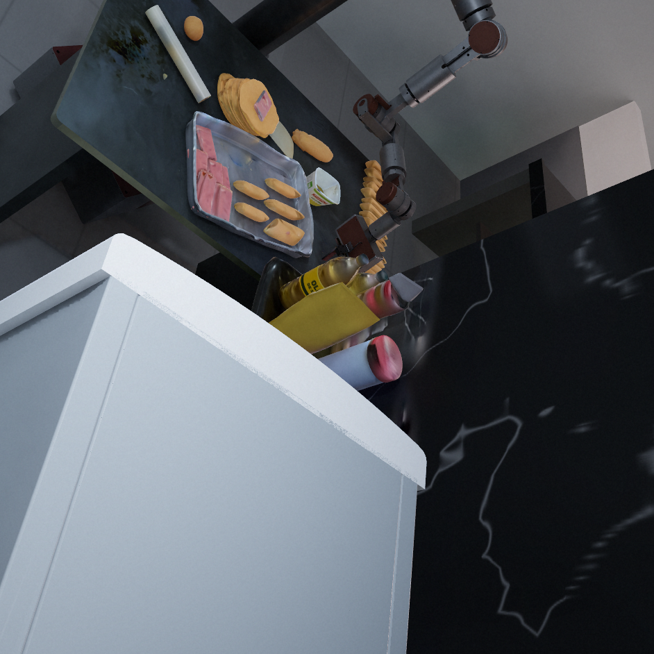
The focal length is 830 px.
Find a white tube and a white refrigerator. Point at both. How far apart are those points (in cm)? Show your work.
White tube: at (174, 46), depth ≈ 232.4 cm
White refrigerator: at (208, 309), depth ≈ 100.9 cm
Difference across the image ≈ 80.4 cm
Depth difference = 232.4 − 100.9 = 131.5 cm
Total distance = √(difference across the image² + depth difference²) = √(80.4² + 131.5²) = 154.1 cm
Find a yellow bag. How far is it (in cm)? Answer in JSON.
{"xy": [332, 322], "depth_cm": 203.9}
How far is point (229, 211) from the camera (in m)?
2.303
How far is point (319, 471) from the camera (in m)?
1.076
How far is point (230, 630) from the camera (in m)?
0.886
